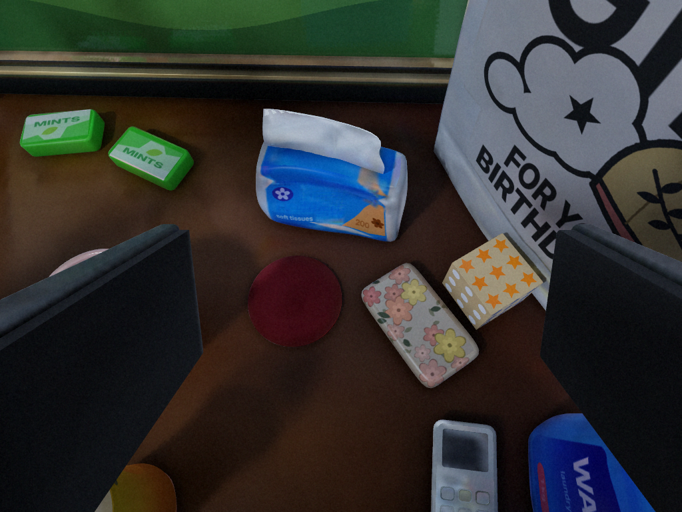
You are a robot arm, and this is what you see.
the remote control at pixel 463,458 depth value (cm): 35.3
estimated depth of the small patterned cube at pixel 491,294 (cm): 36.9
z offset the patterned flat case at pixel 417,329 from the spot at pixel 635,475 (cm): 33.4
